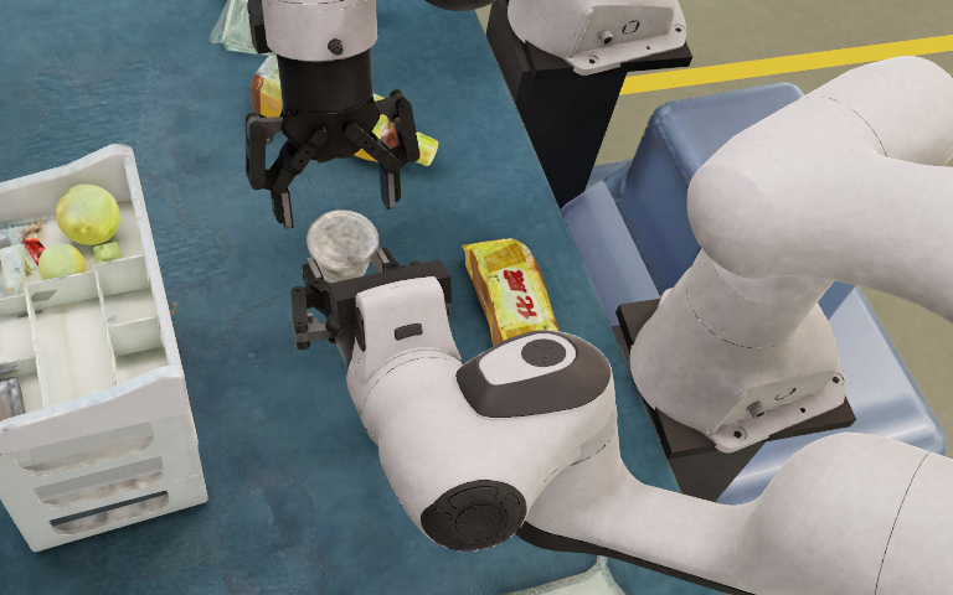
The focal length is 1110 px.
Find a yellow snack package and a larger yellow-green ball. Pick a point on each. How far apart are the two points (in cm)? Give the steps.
Yellow snack package: pixel (494, 267), depth ≈ 112.9 cm
Larger yellow-green ball: pixel (82, 218), depth ≈ 87.3 cm
Gap across the image ≈ 32.9 cm
Depth gap = 112.9 - 87.3 = 25.6 cm
Total distance = √(gap across the image² + depth gap²) = √(32.9² + 25.6²) = 41.7 cm
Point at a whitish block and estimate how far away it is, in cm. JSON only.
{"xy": [14, 273], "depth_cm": 86.8}
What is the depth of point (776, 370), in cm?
103.9
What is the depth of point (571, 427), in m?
0.77
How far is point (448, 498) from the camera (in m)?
0.74
